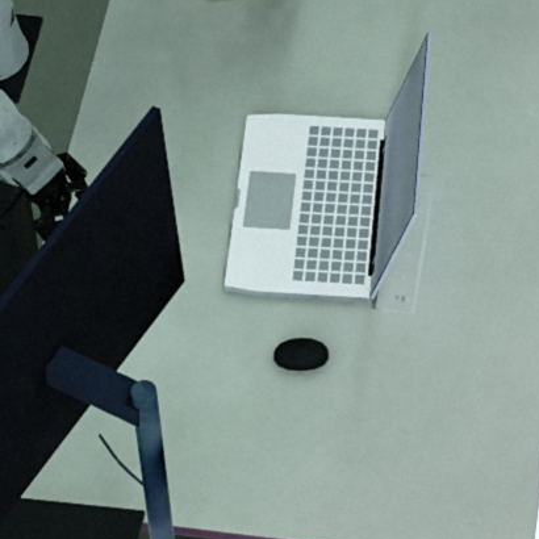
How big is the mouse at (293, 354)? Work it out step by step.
Real span ≈ 9.0 cm
Edges: (273, 354), (328, 354)
Span in pixels = 328 − 273 = 55 px
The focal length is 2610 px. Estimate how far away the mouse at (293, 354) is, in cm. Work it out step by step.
Depth = focal length × real span ÷ span in pixels = 2610 × 9.0 ÷ 55 = 427.1 cm
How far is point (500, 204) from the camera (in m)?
4.49
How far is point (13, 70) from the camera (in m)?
4.64
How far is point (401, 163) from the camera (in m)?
4.35
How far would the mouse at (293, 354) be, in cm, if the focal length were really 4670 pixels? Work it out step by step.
Depth = focal length × real span ÷ span in pixels = 4670 × 9.0 ÷ 55 = 764.2 cm
